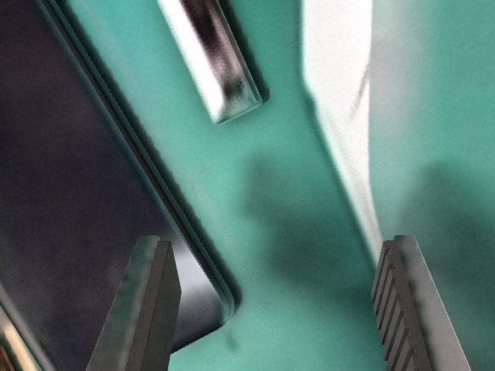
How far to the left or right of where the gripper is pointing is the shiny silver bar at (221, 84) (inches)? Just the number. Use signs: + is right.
-0.7
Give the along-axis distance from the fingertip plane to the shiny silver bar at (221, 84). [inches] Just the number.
2.1
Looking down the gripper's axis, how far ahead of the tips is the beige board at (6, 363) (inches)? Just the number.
0.5
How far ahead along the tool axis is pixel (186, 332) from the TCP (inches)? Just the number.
0.4
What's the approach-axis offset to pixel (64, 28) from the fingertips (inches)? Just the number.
2.8
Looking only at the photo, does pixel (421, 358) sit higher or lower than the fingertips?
lower
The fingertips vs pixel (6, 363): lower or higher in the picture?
higher
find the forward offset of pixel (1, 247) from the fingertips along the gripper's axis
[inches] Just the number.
1.3
